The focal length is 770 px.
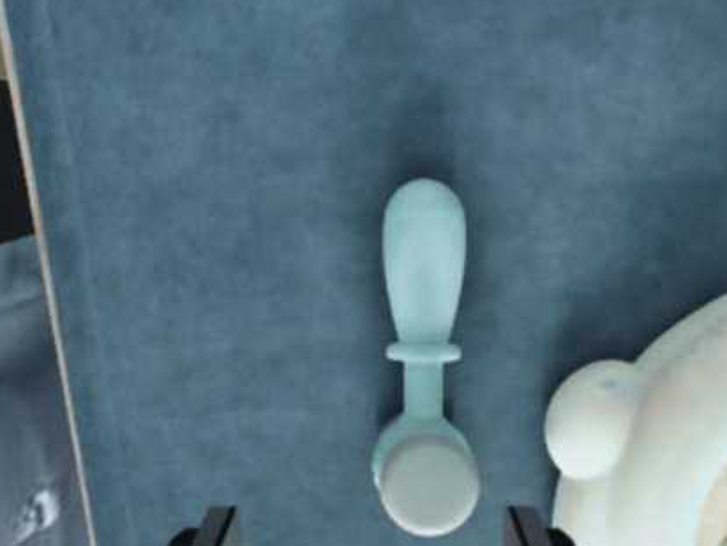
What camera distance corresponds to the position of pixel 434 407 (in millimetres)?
293

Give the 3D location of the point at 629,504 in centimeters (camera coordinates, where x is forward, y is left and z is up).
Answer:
(29.8, -10.1, -8.7)

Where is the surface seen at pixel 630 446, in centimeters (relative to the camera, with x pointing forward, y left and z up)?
(30.0, -10.3, -6.6)

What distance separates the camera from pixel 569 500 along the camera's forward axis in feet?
1.05

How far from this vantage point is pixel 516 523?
0.18 meters

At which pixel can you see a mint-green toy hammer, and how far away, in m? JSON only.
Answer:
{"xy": [413, 463], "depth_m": 0.264}

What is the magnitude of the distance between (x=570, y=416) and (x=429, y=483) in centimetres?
7.8

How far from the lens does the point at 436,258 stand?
287mm

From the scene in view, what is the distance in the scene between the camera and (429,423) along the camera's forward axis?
0.29 metres

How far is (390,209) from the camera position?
0.30 meters

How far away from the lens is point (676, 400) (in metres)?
0.29

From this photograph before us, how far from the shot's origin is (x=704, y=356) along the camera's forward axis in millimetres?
294
